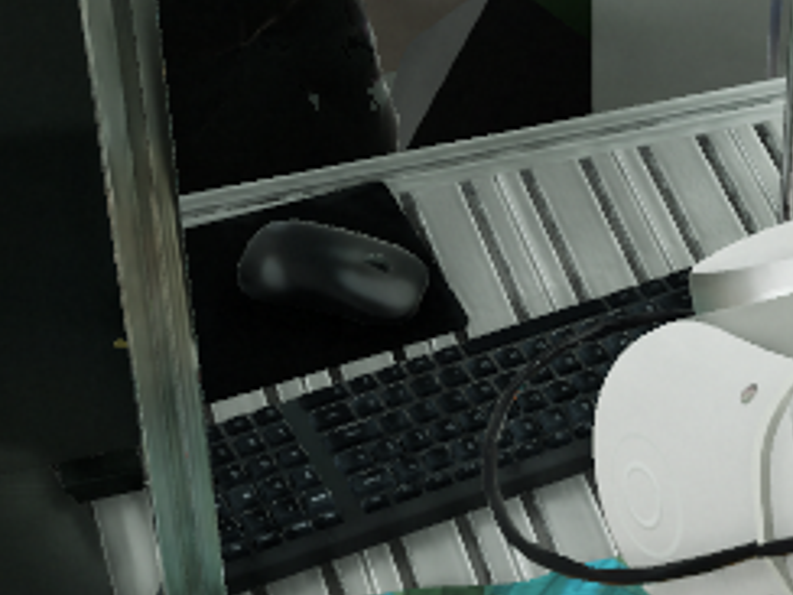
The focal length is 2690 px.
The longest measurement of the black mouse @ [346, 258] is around 0.11m.
